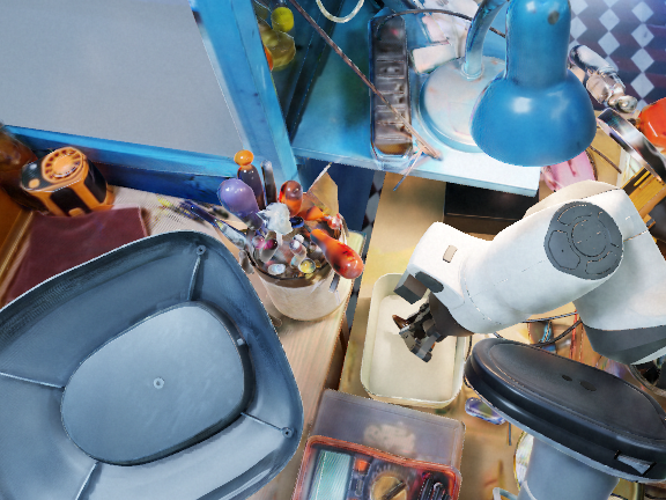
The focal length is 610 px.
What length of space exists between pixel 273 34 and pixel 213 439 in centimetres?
54.7

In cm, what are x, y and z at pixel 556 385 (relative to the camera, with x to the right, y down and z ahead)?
(17.9, 10.9, 48.3)

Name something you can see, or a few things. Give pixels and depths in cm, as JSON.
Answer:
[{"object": "blue desk lamp", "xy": [476, 104], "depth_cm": 58.4}, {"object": "magnifier", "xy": [611, 120], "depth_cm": 60.5}, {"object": "dark grey stand", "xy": [534, 395], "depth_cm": 45.8}]

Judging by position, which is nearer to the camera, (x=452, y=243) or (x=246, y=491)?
(x=246, y=491)

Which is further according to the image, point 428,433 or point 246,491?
point 428,433

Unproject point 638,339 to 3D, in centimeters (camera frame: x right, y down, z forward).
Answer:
(27.9, 8.2, 54.6)

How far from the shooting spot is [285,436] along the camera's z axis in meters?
0.582

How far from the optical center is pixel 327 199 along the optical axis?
66.1 centimetres

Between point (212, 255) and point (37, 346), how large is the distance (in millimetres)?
184

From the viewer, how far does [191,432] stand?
581 millimetres

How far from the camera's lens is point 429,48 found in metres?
0.794

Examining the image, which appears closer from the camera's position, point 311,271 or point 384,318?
point 311,271

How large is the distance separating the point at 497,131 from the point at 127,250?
0.366 m

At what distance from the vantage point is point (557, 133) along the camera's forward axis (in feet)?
1.768

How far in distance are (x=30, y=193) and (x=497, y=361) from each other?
64.8 cm

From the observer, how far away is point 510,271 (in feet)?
1.752

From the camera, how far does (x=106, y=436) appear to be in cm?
57.9

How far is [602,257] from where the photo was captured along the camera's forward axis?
0.498m
